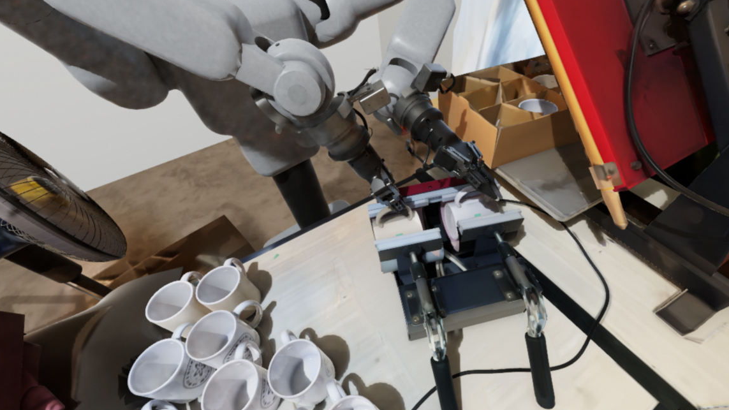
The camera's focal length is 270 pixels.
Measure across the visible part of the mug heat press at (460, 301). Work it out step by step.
Actual size ≈ 23.8 cm
Edge pixels: (403, 317), (538, 281)
Size in the image = √((538 - 403)² + (317 - 281)²) = 140 px
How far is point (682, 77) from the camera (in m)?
0.45
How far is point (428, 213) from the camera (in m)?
0.66
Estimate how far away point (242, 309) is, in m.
0.51
